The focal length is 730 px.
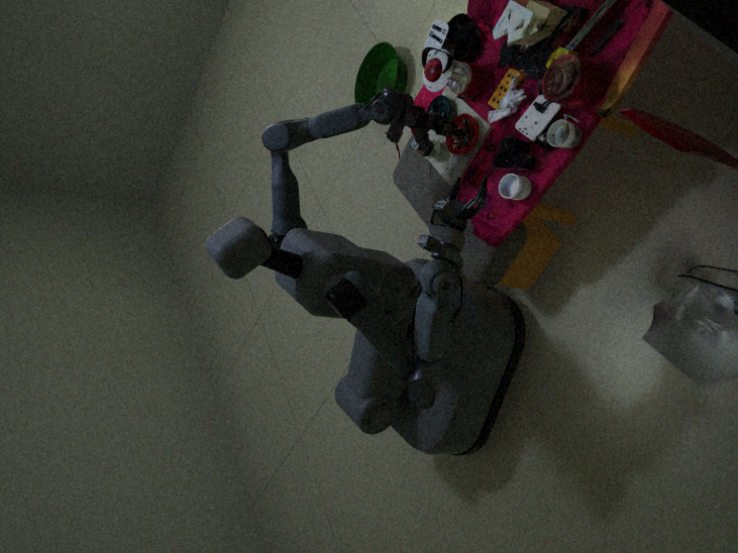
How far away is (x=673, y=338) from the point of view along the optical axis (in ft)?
6.626

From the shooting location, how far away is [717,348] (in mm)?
1924

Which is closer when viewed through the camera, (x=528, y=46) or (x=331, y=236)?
(x=528, y=46)

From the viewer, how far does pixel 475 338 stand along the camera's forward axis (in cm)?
232.5

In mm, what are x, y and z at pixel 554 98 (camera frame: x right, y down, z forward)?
(492, -472, 1932)

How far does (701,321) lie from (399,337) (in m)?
0.817

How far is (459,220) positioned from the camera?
6.349ft

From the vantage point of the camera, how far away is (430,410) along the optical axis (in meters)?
2.435

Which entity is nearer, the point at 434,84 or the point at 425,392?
the point at 425,392

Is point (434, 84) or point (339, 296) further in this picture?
point (434, 84)

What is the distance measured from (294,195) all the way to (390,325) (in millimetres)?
562

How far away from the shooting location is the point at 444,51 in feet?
7.320

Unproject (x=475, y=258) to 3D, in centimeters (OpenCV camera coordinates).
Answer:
(33.7, -5.6, 232.3)

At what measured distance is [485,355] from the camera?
7.657 ft

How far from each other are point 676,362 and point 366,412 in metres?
0.977

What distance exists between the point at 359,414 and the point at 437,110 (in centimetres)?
105.8

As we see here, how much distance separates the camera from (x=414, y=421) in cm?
249.7
